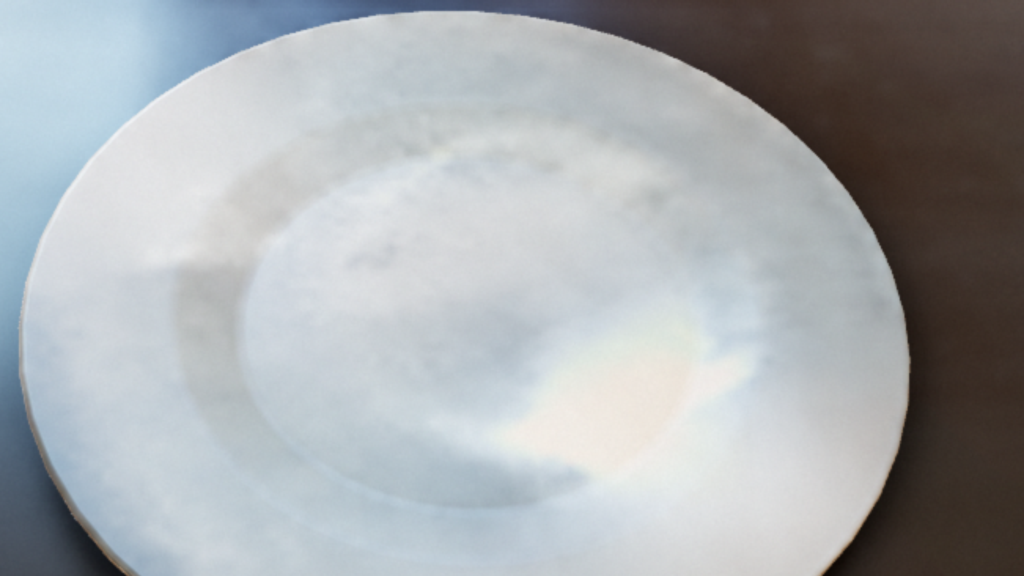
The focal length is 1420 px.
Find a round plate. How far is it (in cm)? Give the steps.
Location: (694, 365)
Edges: (18, 358), (908, 358)
Apparent size = 908 - 18 = 890 px
True size: about 16.6 cm
Depth = focal length * true size / apparent size = 1420 * 16.6 / 890 = 26.5 cm
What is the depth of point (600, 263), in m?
0.29
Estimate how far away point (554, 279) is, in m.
0.28
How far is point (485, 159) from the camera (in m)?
0.30
